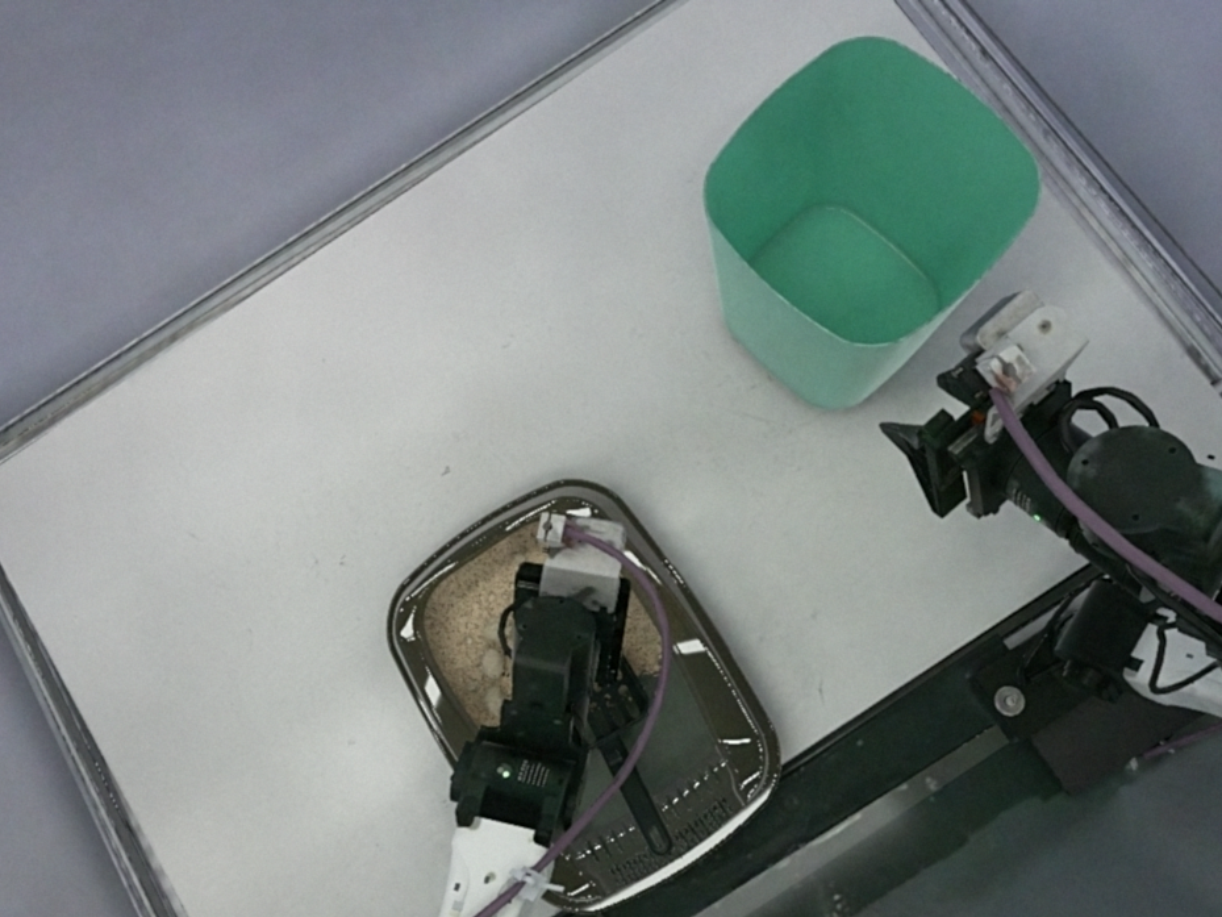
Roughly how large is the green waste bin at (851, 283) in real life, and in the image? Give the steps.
Actual size ~ 28.5 cm
Edges: (736, 338), (966, 85)
Size in the image = sqrt((966 - 736)**2 + (338 - 85)**2) = 342 px
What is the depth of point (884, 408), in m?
1.011
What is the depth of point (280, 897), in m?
1.014
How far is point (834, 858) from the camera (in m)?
0.951
